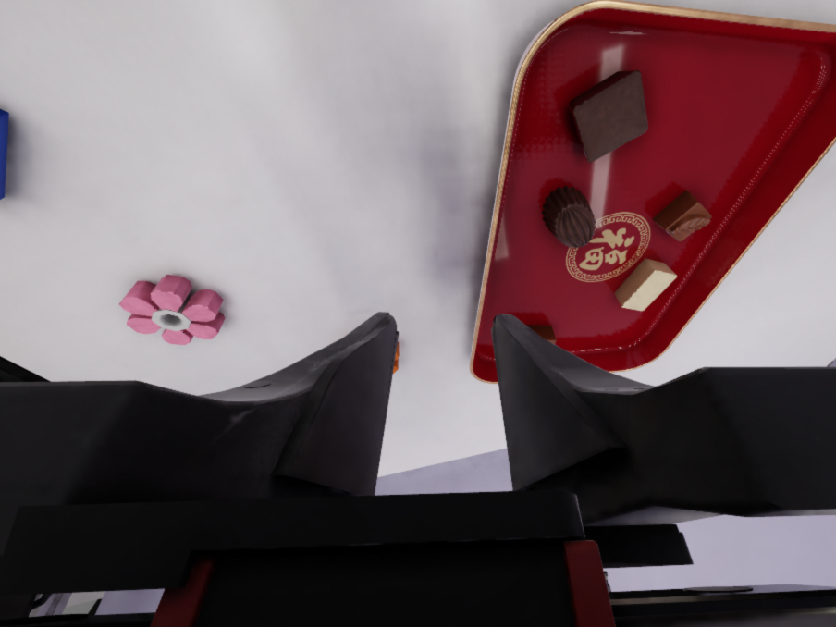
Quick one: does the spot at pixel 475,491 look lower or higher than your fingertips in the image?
lower

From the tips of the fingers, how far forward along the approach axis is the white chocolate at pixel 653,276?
60 millimeters

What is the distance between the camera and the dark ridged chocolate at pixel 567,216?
176 millimeters

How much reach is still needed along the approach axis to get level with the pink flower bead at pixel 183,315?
28 millimeters

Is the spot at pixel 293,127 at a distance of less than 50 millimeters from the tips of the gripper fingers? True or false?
false

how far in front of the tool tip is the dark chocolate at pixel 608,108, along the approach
66 millimeters

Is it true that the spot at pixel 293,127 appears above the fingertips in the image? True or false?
true

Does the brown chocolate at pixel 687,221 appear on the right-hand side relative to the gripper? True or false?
true

